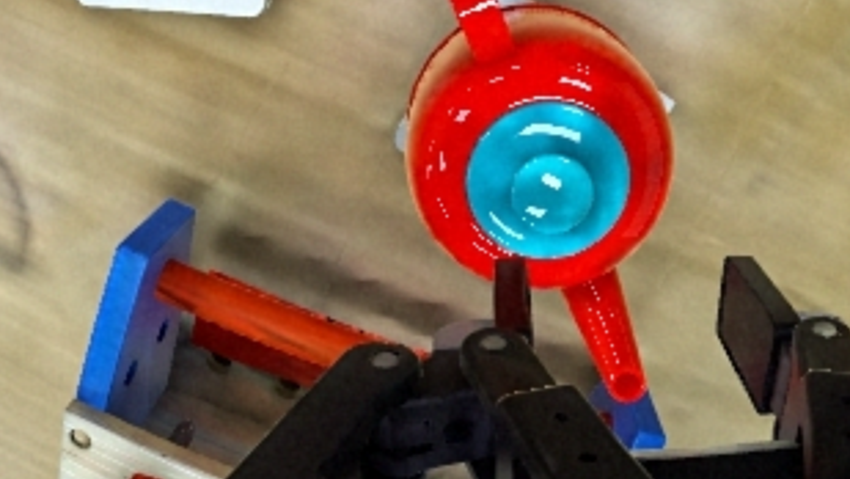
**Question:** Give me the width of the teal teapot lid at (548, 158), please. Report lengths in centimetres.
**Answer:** 5.5 cm

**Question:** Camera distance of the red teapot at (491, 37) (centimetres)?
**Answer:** 22.7 cm

